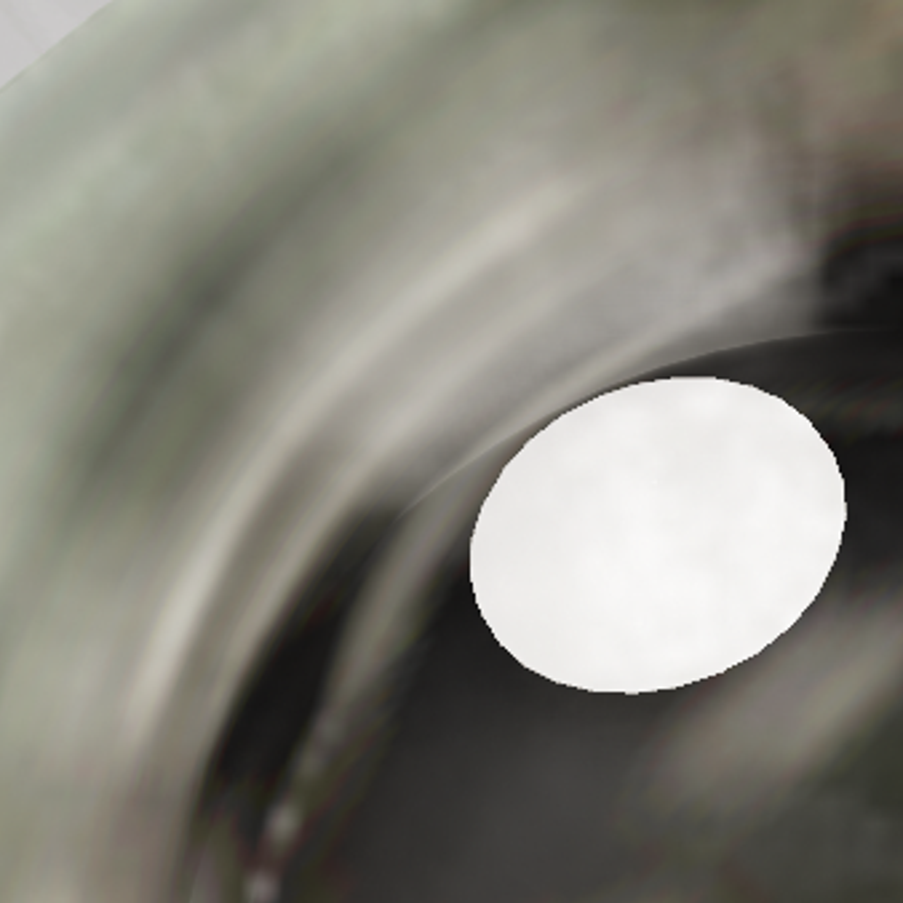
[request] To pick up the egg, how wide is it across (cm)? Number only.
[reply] 5.1
